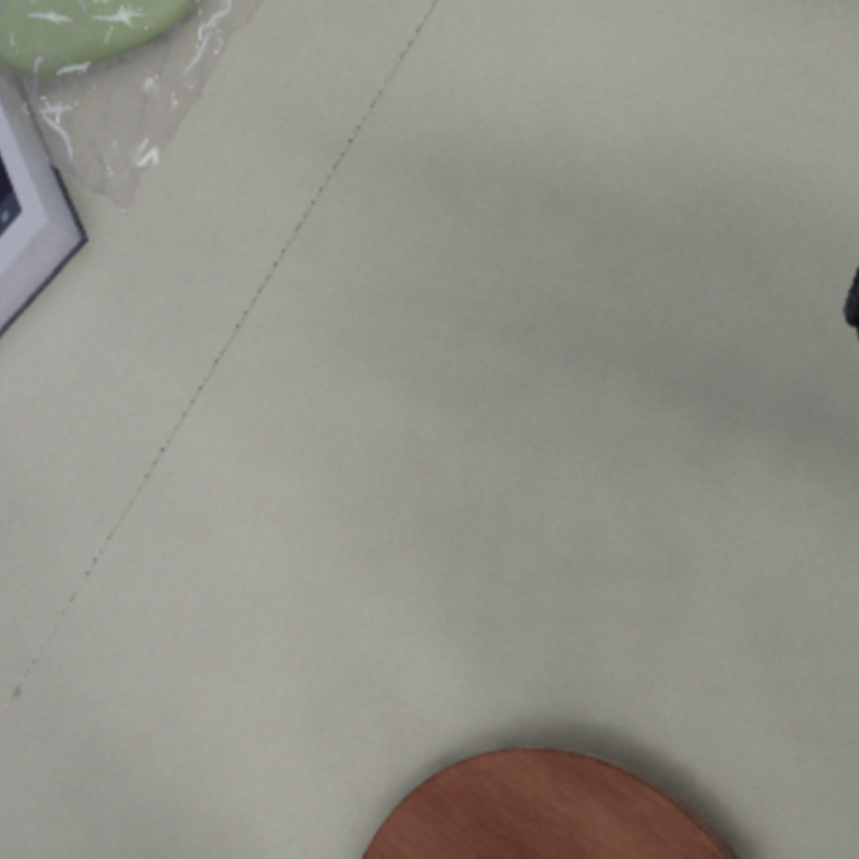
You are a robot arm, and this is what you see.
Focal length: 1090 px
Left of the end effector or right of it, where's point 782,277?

right

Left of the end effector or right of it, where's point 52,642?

left

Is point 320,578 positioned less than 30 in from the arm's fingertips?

yes

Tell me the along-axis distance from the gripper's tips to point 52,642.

23 cm

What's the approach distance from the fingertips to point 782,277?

20 cm

